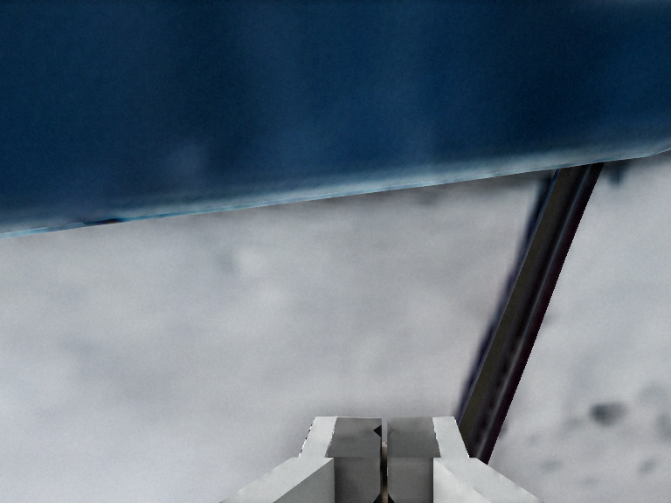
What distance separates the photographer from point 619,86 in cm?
6.7

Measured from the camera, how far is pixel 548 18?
0.058 m

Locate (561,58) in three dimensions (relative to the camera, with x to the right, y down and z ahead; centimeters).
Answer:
(4.0, -3.4, 6.2)

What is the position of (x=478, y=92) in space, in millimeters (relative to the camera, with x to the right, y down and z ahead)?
(25, -28, 62)

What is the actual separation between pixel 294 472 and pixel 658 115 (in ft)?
0.323

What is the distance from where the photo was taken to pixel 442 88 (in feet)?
0.201

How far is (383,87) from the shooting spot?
0.197 ft

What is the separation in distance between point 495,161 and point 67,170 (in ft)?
0.230

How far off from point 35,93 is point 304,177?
36 millimetres

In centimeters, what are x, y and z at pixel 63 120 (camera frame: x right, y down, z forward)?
(-3.7, -1.8, 5.6)

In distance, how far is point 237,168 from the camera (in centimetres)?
6.3

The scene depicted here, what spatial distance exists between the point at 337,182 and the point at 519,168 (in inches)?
1.44

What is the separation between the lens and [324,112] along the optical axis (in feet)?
0.199

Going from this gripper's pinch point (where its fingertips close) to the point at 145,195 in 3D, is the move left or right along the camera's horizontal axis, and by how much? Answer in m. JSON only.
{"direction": "left", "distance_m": 0.041}

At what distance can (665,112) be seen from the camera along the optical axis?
7.1 centimetres

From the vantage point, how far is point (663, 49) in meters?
0.064

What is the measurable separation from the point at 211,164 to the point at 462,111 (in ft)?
0.141

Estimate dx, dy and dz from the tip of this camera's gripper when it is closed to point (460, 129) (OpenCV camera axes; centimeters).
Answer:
(1.1, -6.6, -2.0)

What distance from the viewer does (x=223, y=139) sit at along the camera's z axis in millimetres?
60

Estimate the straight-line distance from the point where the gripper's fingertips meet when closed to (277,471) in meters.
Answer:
0.031
